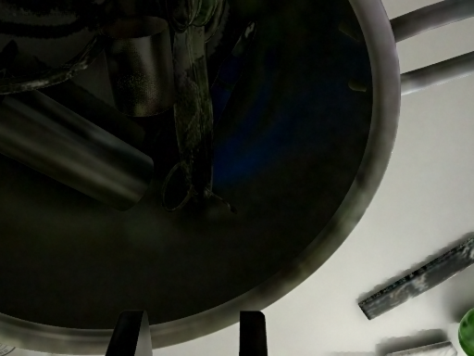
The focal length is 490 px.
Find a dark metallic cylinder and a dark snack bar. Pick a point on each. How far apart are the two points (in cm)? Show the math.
Dark metallic cylinder: at (61, 138), depth: about 21.8 cm
Dark snack bar: at (452, 260), depth: about 41.1 cm
Gap across the image: about 27.4 cm
Depth gap = 41.1 - 21.8 = 19.3 cm
Total distance = sqrt(gap across the image^2 + depth gap^2) = sqrt(27.4^2 + 19.3^2) = 33.5 cm
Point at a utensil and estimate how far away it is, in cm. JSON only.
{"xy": [198, 161], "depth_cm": 23.8}
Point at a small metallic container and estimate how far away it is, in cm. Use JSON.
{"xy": [133, 88], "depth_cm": 21.5}
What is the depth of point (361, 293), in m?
0.410
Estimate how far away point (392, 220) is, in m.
0.367
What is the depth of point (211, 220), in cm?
24.8
